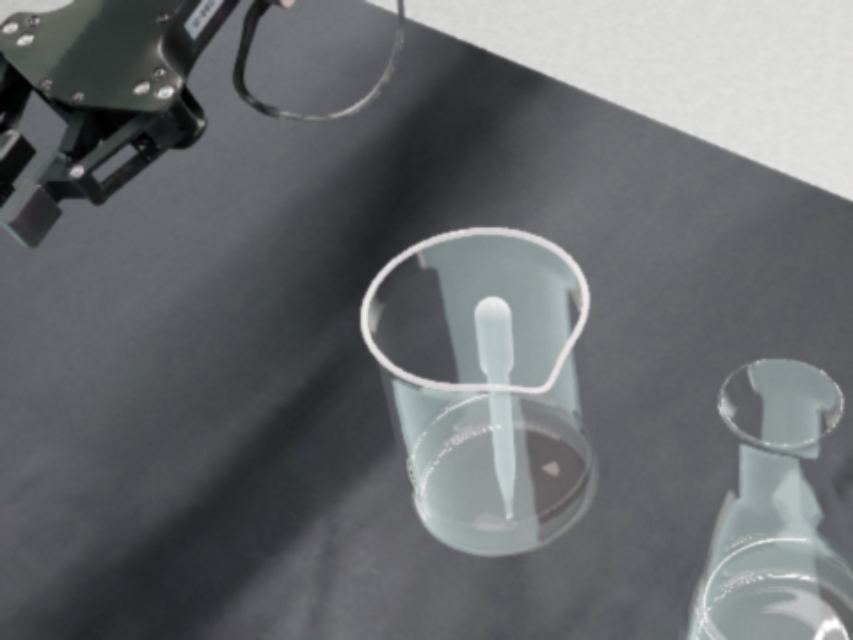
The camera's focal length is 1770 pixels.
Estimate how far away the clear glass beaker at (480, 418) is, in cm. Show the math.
Real size ≈ 14.3 cm
Edge pixels: (470, 229), (488, 556)
Apparent size = √((488 - 470)² + (556 - 229)²) = 327 px
Distance from the camera = focal length · real size / apparent size = 1770 · 14.3 / 327 = 77.4 cm
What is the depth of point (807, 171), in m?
2.095
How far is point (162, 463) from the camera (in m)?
0.844
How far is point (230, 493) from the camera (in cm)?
82.7
